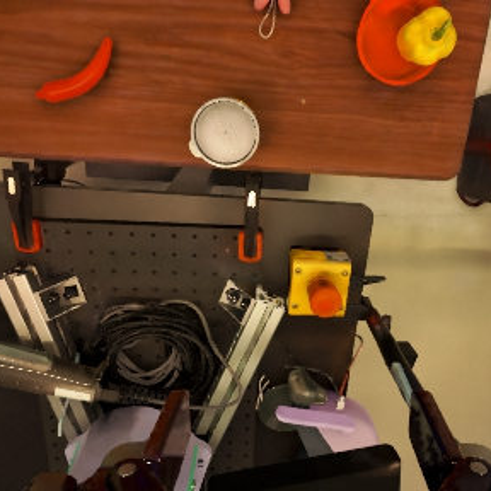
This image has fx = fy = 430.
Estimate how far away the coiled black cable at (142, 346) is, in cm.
53.2
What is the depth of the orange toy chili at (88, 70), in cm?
43.0
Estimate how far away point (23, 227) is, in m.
0.499
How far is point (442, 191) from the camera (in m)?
1.314
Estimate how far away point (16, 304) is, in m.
0.508
